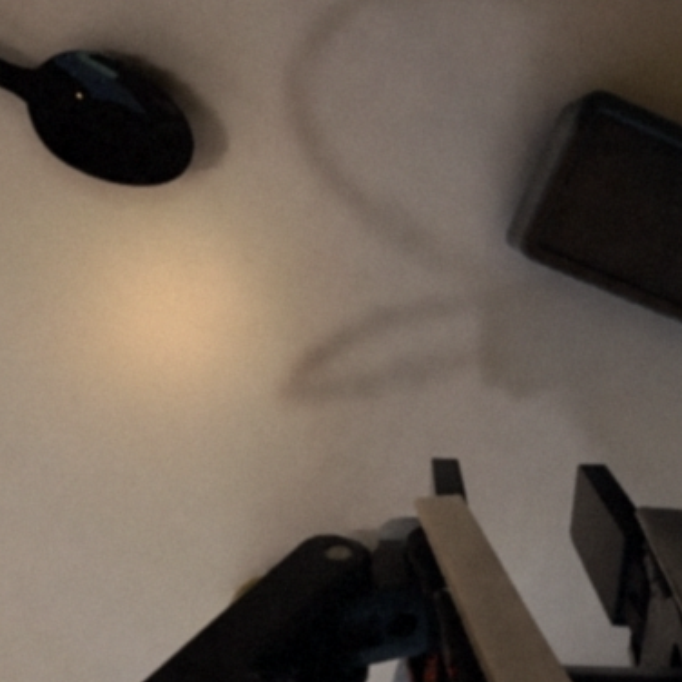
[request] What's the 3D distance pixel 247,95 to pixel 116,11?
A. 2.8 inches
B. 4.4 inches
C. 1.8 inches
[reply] C
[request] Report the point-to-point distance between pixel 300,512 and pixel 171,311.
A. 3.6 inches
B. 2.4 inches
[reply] A
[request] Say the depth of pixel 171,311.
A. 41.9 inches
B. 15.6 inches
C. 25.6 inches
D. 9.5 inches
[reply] D
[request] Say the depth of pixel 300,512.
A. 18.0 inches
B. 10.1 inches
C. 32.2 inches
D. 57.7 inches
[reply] B
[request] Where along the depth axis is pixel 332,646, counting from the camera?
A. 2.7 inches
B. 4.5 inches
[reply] B
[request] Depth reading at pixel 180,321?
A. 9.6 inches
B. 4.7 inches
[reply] A
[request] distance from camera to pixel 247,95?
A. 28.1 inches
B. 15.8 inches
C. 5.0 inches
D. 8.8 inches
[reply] D
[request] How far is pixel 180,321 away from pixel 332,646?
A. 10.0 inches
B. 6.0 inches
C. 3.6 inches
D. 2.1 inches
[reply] B
